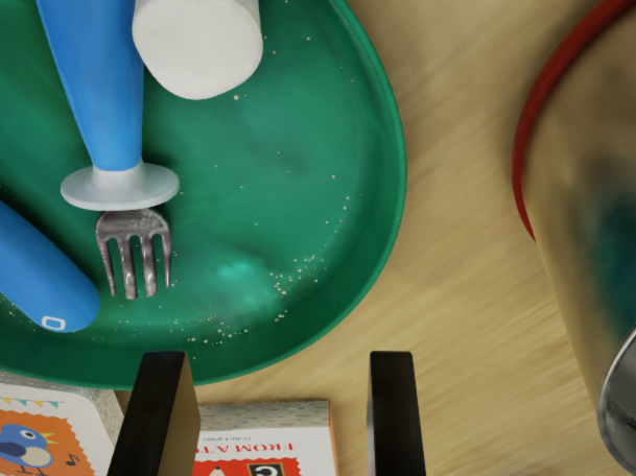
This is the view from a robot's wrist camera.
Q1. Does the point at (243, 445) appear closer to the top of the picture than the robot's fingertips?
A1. no

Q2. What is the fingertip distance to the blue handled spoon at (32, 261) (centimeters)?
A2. 11.8

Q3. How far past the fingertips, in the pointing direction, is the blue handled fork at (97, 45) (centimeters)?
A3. 6.7

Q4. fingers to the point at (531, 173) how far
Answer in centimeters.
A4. 9.2

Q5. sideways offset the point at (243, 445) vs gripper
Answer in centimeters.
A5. left 3.0

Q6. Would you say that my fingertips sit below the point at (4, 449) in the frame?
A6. no

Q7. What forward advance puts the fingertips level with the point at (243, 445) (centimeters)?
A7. 9.0

